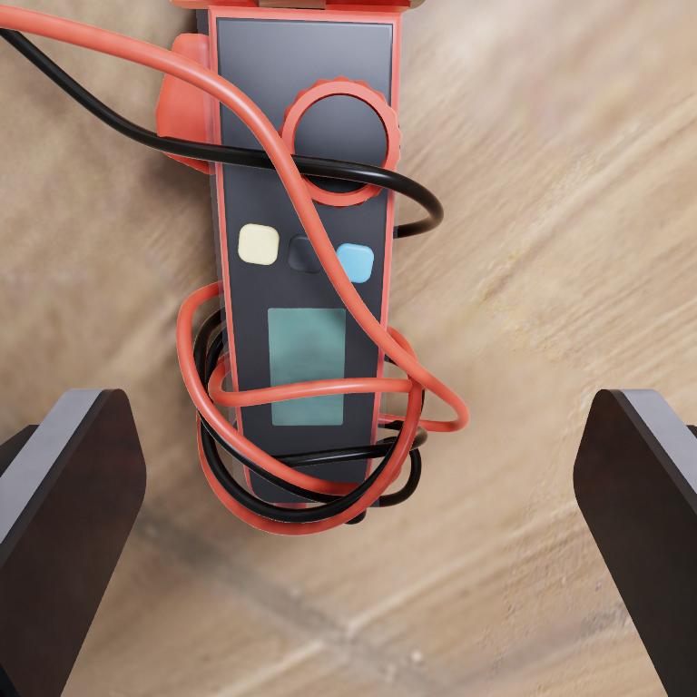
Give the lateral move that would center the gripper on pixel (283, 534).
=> Left: 18 millimeters
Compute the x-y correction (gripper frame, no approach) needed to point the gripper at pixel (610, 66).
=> Right: 68 millimeters; up: 43 millimeters
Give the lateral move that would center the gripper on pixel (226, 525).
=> Left: 54 millimeters
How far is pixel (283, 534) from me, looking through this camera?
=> Roughly 141 millimeters
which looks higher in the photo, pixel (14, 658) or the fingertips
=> The fingertips
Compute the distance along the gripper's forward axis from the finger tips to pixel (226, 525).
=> Roughly 95 millimeters
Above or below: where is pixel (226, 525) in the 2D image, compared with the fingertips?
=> Below
